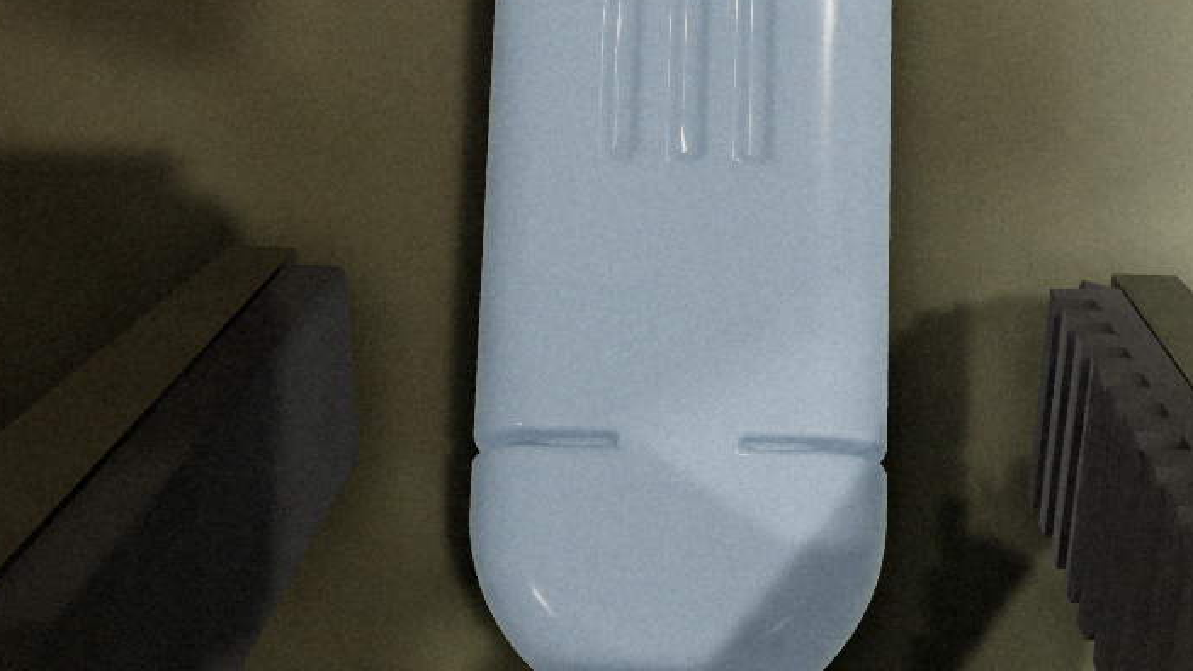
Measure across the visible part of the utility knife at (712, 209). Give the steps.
True size: about 2.3 cm
Opposite edges: (484, 207), (888, 211)
Apparent size = sqrt((888 - 484)^2 + (211 - 207)^2) = 404 px
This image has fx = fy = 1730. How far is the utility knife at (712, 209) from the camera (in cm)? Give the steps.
Distance from the camera = focal length * true size / apparent size = 1730 * 2.3 / 404 = 9.8 cm
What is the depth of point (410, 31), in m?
0.11
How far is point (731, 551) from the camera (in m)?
0.09
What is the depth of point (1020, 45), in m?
0.11
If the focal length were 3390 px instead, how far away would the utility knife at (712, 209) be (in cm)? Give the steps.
Distance from the camera = focal length * true size / apparent size = 3390 * 2.3 / 404 = 19.3 cm
